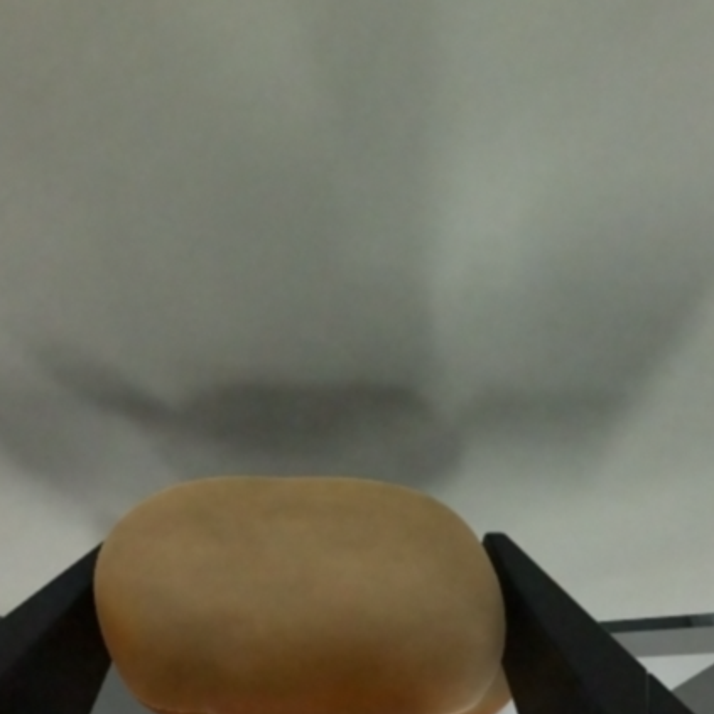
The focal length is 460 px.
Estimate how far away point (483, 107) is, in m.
0.069
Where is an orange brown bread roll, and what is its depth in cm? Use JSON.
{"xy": [306, 645], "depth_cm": 7.0}
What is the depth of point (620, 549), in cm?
22.2
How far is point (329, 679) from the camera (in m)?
0.071
